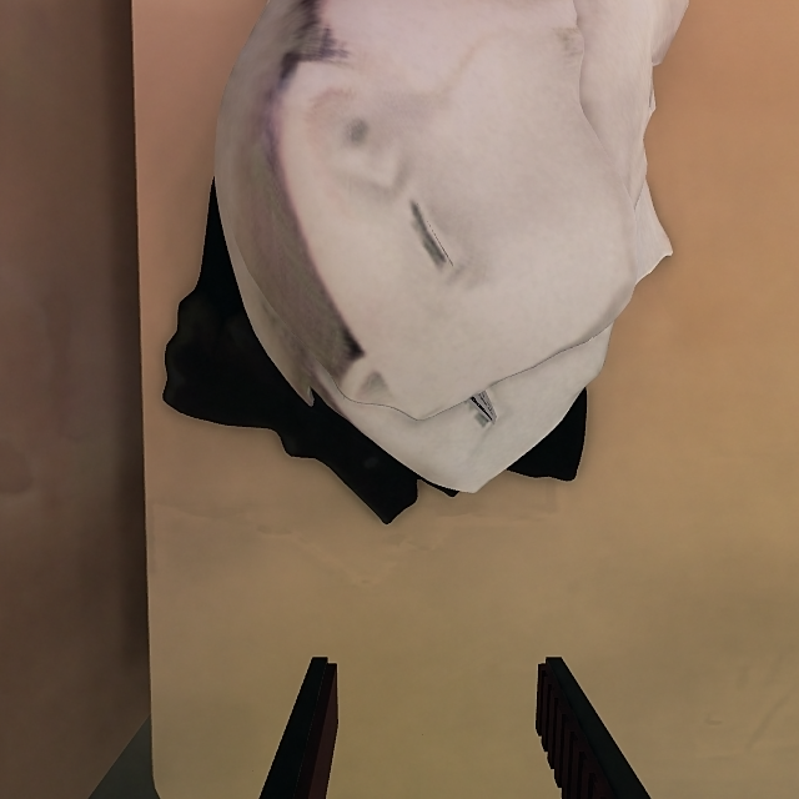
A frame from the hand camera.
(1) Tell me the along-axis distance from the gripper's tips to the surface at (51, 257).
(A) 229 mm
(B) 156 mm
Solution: (A) 229 mm
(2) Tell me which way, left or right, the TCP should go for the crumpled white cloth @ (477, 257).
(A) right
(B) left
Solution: (A) right
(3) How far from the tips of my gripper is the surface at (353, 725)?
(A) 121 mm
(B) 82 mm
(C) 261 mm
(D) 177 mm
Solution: (C) 261 mm
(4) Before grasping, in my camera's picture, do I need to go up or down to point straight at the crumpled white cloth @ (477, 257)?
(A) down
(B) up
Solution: (B) up
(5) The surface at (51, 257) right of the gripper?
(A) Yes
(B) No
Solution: (B) No
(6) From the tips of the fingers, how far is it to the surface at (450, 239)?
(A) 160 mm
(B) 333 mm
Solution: (A) 160 mm
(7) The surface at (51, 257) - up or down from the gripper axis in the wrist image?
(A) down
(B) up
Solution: (B) up
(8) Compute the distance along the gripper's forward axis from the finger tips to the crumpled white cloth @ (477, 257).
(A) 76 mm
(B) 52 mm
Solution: (B) 52 mm
